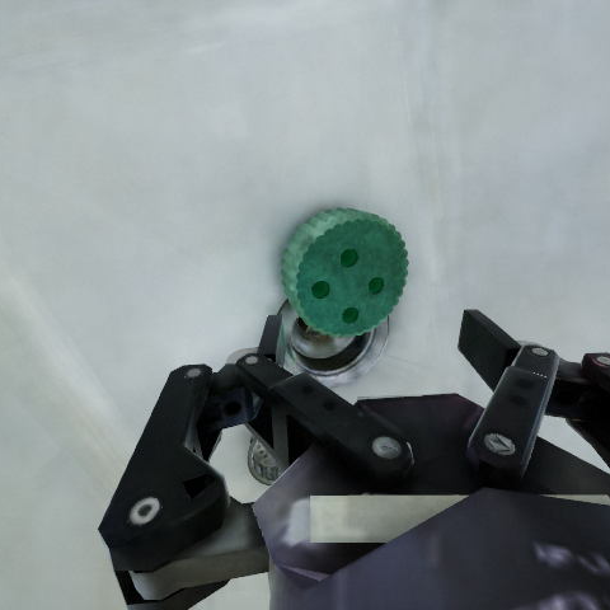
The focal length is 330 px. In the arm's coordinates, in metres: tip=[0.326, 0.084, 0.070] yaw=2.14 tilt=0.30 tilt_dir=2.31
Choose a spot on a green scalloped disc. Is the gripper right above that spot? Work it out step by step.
Green scalloped disc: pixel (339, 296)
Where the gripper would land: (320, 280)
Offset right in the picture: about 0.015 m
Offset up in the picture: about -0.014 m
Picture right, in the arm's axes = (cos(yaw), sin(yaw)) = (cos(2.14), sin(2.14)) = (-0.539, 0.842)
Picture up, in the arm's axes = (-sin(yaw), cos(yaw)) = (-0.842, -0.539)
Move = offset right * picture right + offset up * picture up = 0.015 * (-0.539, 0.842) + (-0.014) * (-0.842, -0.539) = (0.004, 0.020) m
Target = tip + move = (0.326, 0.084) + (0.004, 0.020) = (0.330, 0.104) m
Distance to move = sqrt(0.004^2 + 0.020^2) = 0.02040 m
Lined up (within 0.02 m)? 0.02040 >= 0.02, so no
